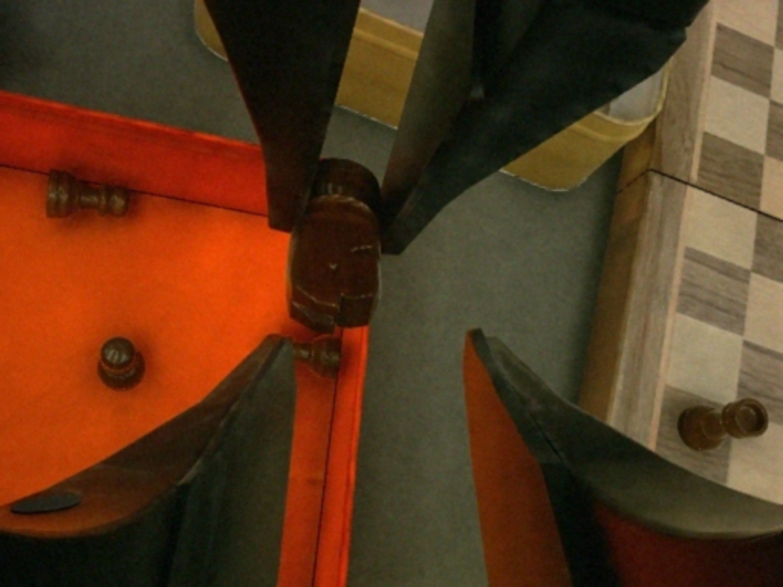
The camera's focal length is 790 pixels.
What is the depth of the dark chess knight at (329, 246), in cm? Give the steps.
Real size ≈ 1.8 cm
Endpoints: (289, 246), (380, 246)
Size in the image = 380 − 289 = 91 px
Depth = focal length × real size / size in the image = 790 × 1.8 / 91 = 15.6 cm
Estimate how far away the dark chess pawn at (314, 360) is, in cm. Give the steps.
Real size ≈ 1.3 cm
Endpoints: (314, 338), (314, 374)
Size in the image = 374 − 338 = 36 px
Depth = focal length × real size / size in the image = 790 × 1.3 / 36 = 28.5 cm
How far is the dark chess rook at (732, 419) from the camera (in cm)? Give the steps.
Real size ≈ 3.3 cm
Endpoints: (679, 433), (765, 412)
Size in the image = √((765 − 679)² + (433 − 412)²) = 89 px
Depth = focal length × real size / size in the image = 790 × 3.3 / 89 = 29.3 cm
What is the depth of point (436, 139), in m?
0.136
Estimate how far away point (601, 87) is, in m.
0.118
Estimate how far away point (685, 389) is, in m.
0.301
